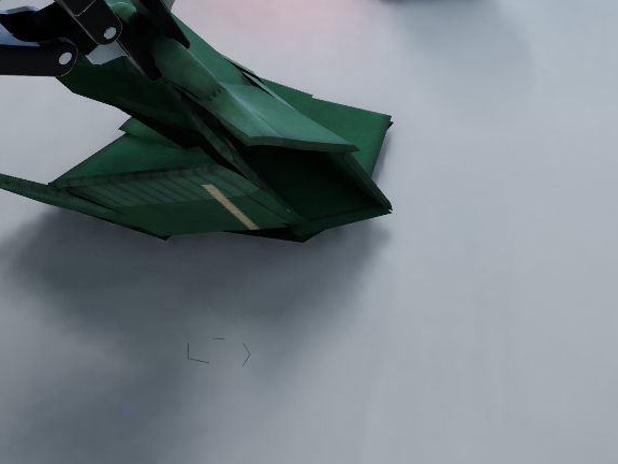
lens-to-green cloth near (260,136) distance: 17.3 inches
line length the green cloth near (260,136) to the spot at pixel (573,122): 12.9 inches
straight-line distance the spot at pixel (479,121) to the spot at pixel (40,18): 14.0 inches
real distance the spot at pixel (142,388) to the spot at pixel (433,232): 7.4 inches
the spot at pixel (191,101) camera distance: 18.0 inches
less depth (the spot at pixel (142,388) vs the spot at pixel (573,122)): the spot at pixel (142,388)
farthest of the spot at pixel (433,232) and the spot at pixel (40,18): the spot at pixel (433,232)
